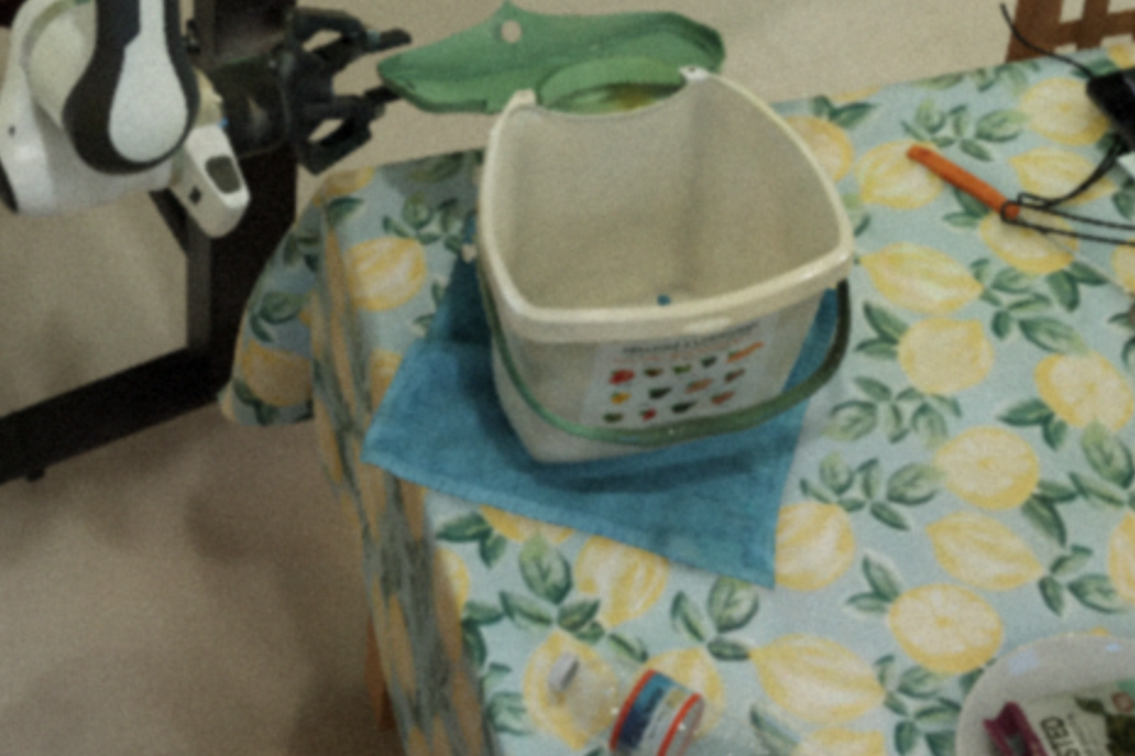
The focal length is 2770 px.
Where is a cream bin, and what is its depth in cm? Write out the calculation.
Pixel: (688, 214)
Edge pixels: (477, 270), (807, 146)
Size in the image = √((807 - 477)² + (270 - 146)²) = 353 px
True size ≈ 27.1 cm
Distance = focal length × true size / size in the image = 2770 × 27.1 / 353 = 212.7 cm
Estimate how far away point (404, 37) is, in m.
2.19
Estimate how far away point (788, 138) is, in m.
2.05
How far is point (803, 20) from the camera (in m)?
3.48
